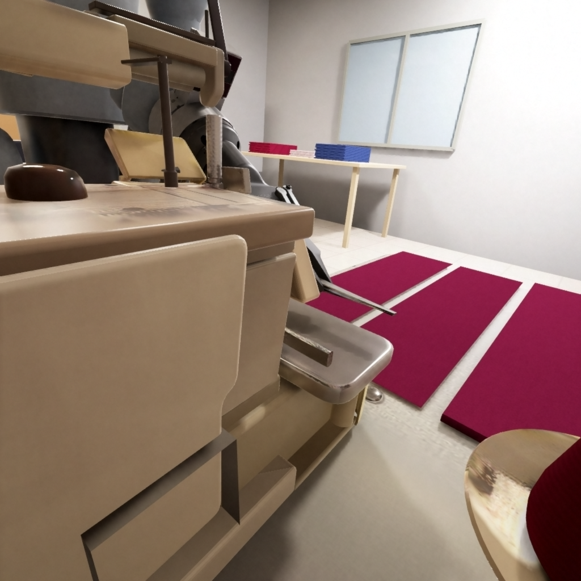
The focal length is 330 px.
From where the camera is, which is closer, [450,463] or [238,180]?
[238,180]

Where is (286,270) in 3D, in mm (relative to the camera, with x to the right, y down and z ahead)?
(-2, -11, 176)

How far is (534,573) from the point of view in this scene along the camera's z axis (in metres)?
0.104

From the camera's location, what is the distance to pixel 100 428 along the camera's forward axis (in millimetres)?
107

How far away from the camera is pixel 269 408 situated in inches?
7.74

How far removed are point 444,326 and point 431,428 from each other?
0.205 meters

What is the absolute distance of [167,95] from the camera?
0.167 metres

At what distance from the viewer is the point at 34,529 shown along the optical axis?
0.101 m

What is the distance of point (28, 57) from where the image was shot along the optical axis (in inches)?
6.01

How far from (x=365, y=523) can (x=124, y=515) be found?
151mm

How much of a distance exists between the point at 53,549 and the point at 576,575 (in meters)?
0.158

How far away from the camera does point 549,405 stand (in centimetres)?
30.8

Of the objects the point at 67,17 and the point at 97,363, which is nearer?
the point at 97,363

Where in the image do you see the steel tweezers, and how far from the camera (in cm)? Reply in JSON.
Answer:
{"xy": [361, 299], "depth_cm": 25.2}

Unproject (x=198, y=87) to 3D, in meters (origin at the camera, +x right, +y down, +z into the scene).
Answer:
(-0.065, -0.145, 0.235)

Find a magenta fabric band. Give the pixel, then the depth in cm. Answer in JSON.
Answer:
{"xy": [450, 332], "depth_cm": 43.9}

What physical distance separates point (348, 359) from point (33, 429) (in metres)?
0.168

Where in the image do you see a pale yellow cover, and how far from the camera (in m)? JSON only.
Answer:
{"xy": [125, 147], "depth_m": 0.203}

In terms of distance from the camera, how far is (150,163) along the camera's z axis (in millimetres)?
208

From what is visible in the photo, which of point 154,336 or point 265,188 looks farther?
point 265,188
